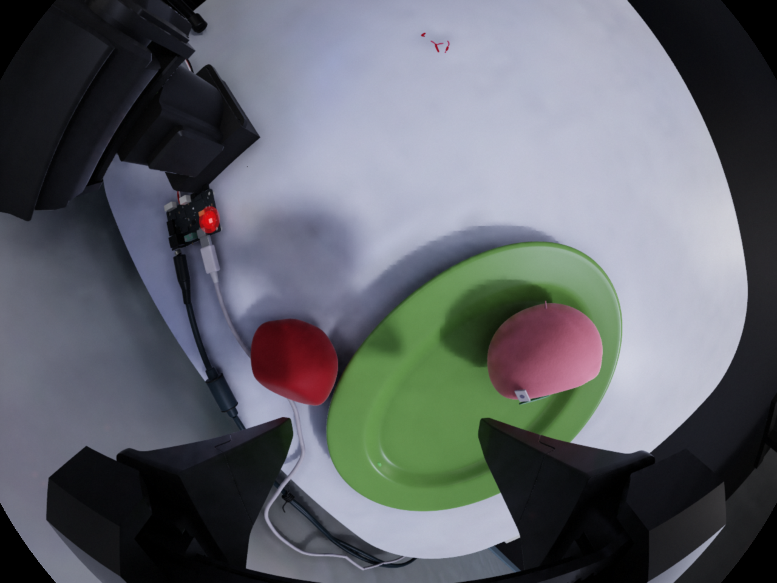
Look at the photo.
Query: Point the gripper at the white cable located at (285, 483): going by the camera picture, up or down?
Result: down
Query: Tell me how far into the scene the white cable located at (285, 483) sits, measured from the camera. In cm, please. Just the number.
Result: 20.5
Query: The circuit board located at (198, 211) relative to the end effector axis, up/down, as seen from the wrist camera (cm)? Just the number. Positive means up.
Result: 10.5
Query: to point at the red toy located at (295, 375) how must the gripper move in left right and up down
In cm, please. Just the number. Count right and up as positive.
Result: [-4.6, 1.4]
Query: Should the jaws be shifted right to match up with the white cable located at (285, 483)? (Y/N)
Result: N.
Query: Are my finger tips less than 7 cm off from the black cable located at (220, 390)? (Y/N)
Result: N.
Query: How far apart are the fingertips and the spot at (541, 344) (cm)? Just the number.
Result: 8.1
Query: Where is the spot at (138, 279) relative to my fingertips, in my own frame (cm)? Just the number. Positive means right and up and forward.
Result: [-25.3, 5.2, 12.2]
